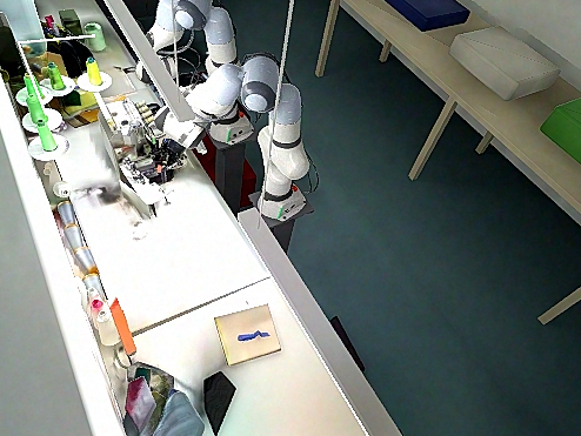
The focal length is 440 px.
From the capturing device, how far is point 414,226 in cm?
307.1

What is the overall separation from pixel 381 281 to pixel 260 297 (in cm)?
129.3

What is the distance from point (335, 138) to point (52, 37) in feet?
6.717

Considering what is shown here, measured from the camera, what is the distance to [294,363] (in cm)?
153.1

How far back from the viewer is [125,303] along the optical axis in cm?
157.4

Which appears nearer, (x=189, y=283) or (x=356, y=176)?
(x=189, y=283)

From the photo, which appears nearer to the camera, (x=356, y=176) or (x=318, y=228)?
(x=318, y=228)

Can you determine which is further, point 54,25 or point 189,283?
point 54,25

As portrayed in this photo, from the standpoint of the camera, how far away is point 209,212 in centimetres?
187.1

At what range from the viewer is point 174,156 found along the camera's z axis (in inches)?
70.86

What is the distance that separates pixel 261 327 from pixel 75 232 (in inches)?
31.32

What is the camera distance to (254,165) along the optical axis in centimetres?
320.3

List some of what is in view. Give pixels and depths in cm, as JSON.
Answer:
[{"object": "black cloth", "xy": [220, 384], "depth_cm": 143.1}, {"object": "yellow thread cone", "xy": [89, 62], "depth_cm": 189.8}, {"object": "sewing machine", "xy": [129, 123], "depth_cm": 171.5}, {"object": "pale green thread spool", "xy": [94, 31], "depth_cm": 233.5}, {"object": "white thread stand disc", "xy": [81, 82], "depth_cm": 197.2}]

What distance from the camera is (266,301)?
165.8 cm

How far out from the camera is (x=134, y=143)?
178.8 cm

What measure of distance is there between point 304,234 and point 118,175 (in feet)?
4.314

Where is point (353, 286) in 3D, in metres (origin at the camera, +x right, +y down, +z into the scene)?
(0.386, 0.418, 2.708)

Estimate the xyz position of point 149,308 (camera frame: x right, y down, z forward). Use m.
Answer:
(-0.500, 0.322, 1.576)
